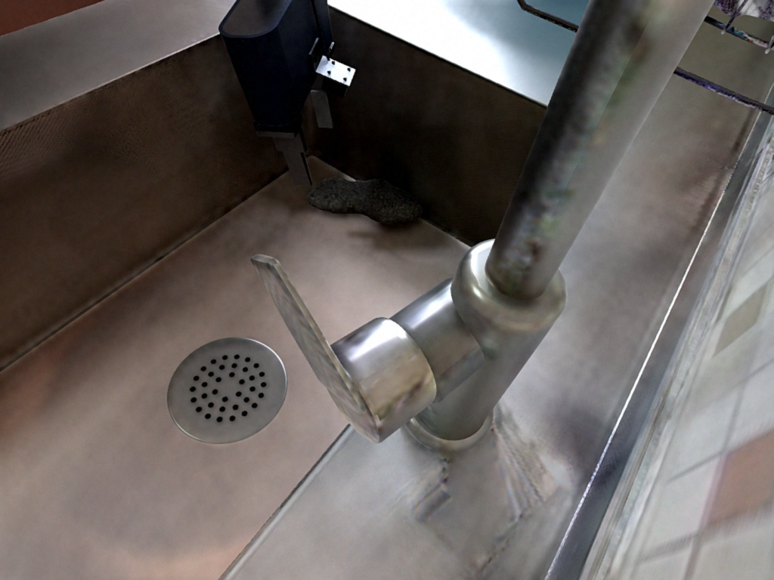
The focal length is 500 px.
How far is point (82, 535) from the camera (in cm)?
39.9
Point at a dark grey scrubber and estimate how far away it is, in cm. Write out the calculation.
Pixel: (333, 194)
Opposite edges: (315, 187), (422, 209)
Size in pixels = √((422 − 315)² + (209 − 187)²) = 109 px
Actual size ≈ 14.0 cm
Distance from the camera = focal length × actual size / size in pixels = 500 × 14.0 / 109 = 64.2 cm
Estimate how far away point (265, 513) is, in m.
0.421
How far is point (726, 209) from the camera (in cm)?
37.1
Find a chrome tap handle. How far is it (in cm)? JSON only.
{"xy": [376, 372], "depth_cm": 16.6}
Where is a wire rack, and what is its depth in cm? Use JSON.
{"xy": [755, 106], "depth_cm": 27.6}
